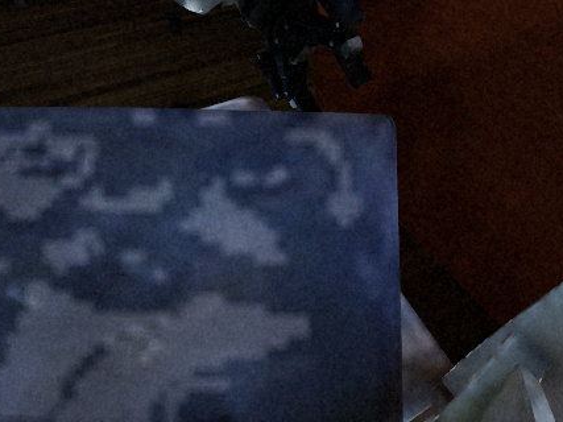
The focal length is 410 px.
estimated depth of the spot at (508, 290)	44.9 centimeters
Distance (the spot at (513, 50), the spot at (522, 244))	18.5 centimeters
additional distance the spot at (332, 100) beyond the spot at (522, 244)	24.1 centimeters
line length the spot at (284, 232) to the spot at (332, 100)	39.9 centimeters
